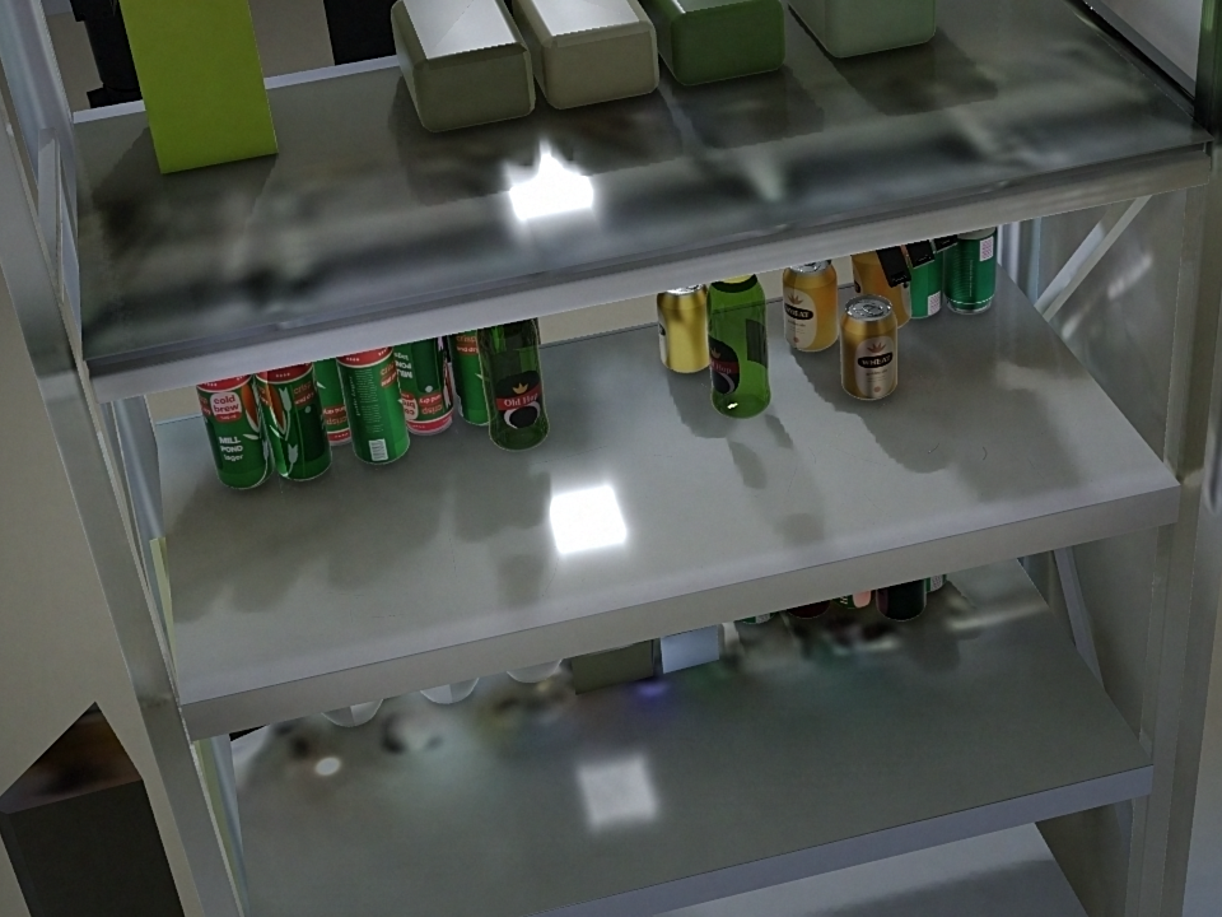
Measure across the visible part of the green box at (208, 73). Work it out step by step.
True span ≈ 12.3 cm
Opposite edges: (140, 88), (260, 63)
Apparent span = √((260 − 140)² + (88 − 63)²) = 123 px
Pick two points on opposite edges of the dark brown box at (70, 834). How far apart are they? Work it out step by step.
True span ≈ 17.7 cm
Opposite edges: (9, 857), (151, 804)
Apparent span = √((151 − 9)² + (857 − 804)²) = 152 px
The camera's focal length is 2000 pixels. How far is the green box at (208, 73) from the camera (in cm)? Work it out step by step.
Distance from the camera = focal length × true span / apparent span = 2000 × 12.3 / 123 = 200.0 cm
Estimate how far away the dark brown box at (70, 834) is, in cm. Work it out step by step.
Distance from the camera = focal length × true span / apparent span = 2000 × 17.7 / 152 = 232.9 cm
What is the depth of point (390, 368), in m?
2.28
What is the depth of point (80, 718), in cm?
240.3
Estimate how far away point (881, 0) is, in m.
2.13
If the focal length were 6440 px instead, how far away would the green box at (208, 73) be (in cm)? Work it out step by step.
Distance from the camera = focal length × true span / apparent span = 6440 × 12.3 / 123 = 644.0 cm
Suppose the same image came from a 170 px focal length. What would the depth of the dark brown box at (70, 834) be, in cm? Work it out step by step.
Distance from the camera = focal length × true span / apparent span = 170 × 17.7 / 152 = 19.8 cm
